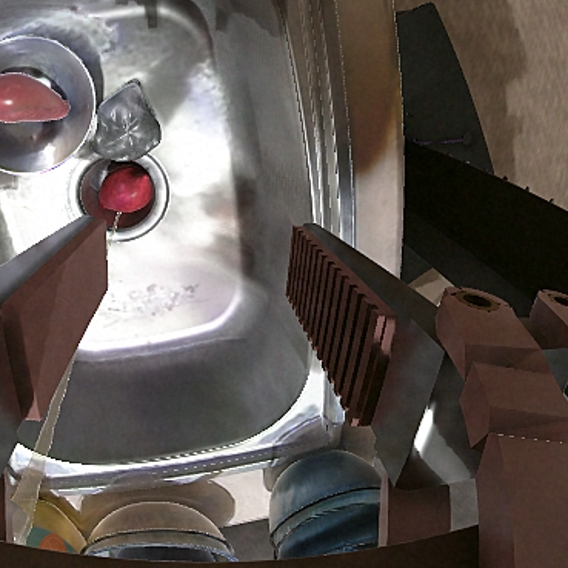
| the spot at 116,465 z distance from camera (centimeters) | 37.3 |
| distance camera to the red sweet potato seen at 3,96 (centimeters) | 26.8 |
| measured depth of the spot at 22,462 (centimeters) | 34.2 |
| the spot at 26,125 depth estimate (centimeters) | 32.8 |
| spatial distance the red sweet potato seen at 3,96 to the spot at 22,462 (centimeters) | 36.4 |
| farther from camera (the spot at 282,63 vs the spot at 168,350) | spot at 168,350 |
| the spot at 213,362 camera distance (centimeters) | 48.8 |
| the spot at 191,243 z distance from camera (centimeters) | 44.8 |
